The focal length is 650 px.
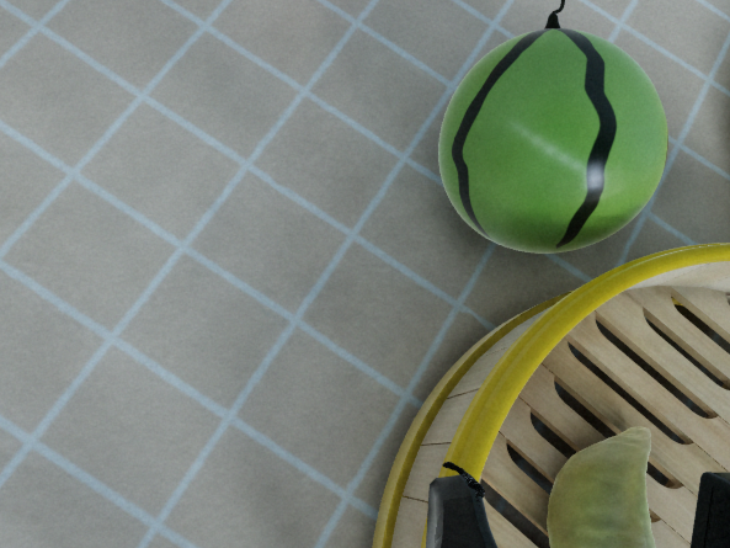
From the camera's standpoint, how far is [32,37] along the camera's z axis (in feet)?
0.773

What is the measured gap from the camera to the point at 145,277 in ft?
0.731

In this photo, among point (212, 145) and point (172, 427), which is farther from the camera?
point (212, 145)

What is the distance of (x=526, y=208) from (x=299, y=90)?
106 mm

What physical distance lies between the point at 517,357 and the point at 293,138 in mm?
123

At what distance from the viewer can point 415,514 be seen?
18.8cm

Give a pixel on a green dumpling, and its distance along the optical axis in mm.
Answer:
(608, 478), 191 mm

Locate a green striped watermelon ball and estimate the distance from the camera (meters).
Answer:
[528,158], 0.191 meters

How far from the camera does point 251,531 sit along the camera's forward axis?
210 mm

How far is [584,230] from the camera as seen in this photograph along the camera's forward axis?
20.5cm

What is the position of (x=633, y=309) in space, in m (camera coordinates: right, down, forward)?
(0.093, 0.012, 0.227)

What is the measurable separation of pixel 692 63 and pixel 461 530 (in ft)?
0.908

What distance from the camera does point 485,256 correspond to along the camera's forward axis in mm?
250

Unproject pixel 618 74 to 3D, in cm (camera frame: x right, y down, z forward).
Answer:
(7.5, -5.9, 19.0)

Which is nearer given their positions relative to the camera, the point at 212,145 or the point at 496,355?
the point at 496,355

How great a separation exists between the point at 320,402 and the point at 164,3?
6.57 inches

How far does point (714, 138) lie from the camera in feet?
0.933

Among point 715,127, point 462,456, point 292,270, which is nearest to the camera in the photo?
point 462,456

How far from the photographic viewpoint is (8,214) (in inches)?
8.60
